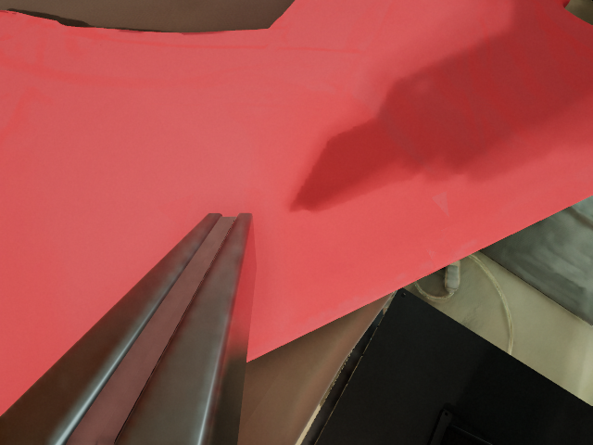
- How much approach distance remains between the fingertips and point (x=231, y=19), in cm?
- 16.4 cm
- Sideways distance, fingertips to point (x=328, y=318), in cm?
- 3.1 cm to the right
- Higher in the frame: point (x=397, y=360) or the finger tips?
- the finger tips
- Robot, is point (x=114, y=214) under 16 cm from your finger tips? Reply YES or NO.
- YES
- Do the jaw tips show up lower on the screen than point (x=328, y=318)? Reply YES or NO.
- NO
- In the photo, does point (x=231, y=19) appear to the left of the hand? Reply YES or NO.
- YES
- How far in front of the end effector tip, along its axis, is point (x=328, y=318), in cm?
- 0.5 cm
